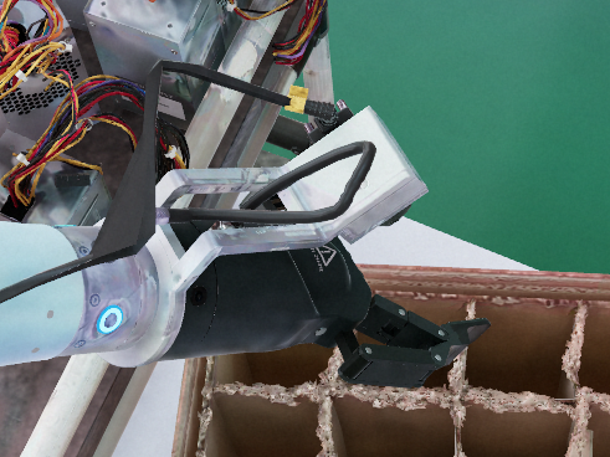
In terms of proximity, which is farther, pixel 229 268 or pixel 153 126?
pixel 229 268

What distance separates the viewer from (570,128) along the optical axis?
2199 mm

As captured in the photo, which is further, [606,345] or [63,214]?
[606,345]

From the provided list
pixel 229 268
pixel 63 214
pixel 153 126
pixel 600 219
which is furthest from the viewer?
pixel 600 219

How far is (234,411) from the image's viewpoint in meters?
1.229

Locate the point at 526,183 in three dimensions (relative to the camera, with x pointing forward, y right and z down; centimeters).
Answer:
(216.9, 30.1, -6.2)

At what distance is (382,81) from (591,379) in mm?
982

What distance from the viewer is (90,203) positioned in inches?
47.38

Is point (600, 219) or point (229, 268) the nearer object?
point (229, 268)

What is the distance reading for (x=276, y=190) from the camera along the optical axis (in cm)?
74.1

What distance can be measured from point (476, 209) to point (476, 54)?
24.4cm

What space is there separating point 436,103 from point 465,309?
3.410 ft

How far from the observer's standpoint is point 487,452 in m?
1.284

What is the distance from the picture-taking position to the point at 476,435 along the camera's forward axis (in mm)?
1246

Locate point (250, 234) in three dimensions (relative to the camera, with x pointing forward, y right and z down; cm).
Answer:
(73.2, -2.5, 0.3)

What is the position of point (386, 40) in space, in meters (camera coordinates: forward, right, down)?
(2.281, 0.117, -0.269)

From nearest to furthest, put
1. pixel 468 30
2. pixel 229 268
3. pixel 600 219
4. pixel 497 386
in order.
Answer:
pixel 229 268 < pixel 497 386 < pixel 600 219 < pixel 468 30

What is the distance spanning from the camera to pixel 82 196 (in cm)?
118.7

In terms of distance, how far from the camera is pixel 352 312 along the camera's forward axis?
2.732 ft

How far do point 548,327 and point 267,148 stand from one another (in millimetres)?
1027

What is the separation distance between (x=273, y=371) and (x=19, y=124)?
0.987 feet

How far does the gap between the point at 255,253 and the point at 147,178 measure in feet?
0.376

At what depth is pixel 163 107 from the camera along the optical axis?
1354 millimetres
